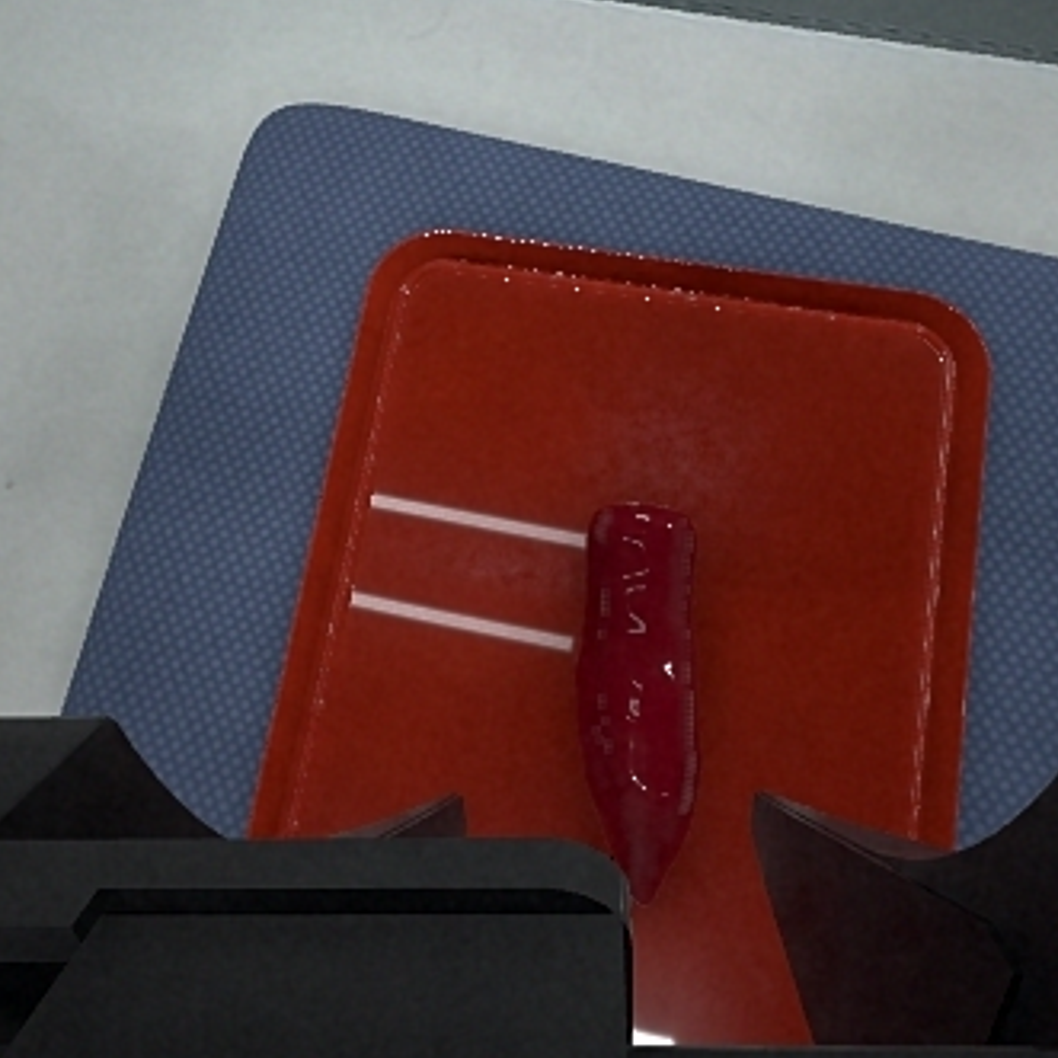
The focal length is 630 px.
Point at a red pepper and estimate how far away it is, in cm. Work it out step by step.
Position in the image: (650, 823)
Edge pixels: (632, 502), (644, 907)
Span in pixels = sqrt((644 - 632)**2 + (907 - 502)**2) = 405 px
Physical span ~ 12.9 cm
Distance = focal length * physical span / span in pixels = 630 * 12.9 / 405 = 20.1 cm
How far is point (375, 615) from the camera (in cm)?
23.8
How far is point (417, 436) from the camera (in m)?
0.248
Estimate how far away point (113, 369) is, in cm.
32.7
